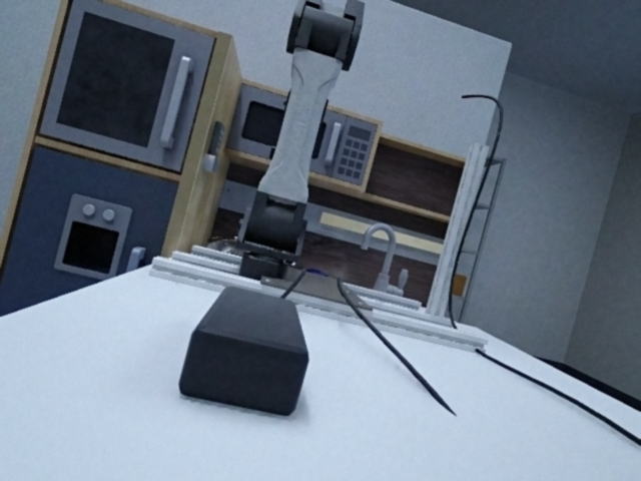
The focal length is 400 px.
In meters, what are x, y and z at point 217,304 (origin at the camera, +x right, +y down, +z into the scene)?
(-0.062, 0.038, 0.237)

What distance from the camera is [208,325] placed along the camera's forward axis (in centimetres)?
19.0

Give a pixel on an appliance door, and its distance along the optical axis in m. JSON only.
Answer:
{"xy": [117, 89], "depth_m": 0.718}

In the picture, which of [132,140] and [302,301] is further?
[132,140]

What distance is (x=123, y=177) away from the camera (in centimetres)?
72.7

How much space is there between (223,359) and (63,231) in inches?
26.87

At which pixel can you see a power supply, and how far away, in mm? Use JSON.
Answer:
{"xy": [258, 352], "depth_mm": 185}

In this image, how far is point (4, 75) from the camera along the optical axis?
1.117 meters

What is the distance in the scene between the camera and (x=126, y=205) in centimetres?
72.9

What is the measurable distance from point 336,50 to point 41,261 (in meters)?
0.630

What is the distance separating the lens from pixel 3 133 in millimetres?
1123

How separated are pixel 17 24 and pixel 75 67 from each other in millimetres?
654

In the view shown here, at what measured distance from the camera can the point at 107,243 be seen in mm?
774

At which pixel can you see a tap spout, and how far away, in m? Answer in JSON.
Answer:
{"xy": [389, 255], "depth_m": 1.038}

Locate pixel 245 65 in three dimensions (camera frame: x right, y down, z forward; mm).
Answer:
(-225, -528, 1194)

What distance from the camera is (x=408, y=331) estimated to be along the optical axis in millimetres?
465

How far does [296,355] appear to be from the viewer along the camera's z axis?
0.188 metres

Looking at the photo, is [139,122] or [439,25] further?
[439,25]

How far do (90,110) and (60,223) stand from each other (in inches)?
8.35

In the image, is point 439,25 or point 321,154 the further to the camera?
point 439,25
